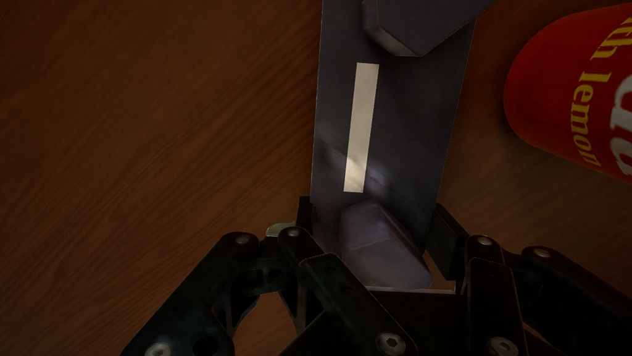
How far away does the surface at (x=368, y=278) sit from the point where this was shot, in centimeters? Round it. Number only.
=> 12
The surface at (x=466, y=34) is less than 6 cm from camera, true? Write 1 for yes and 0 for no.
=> 0
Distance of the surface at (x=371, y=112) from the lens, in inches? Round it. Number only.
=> 5
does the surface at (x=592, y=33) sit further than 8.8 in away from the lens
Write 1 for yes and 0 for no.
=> 0
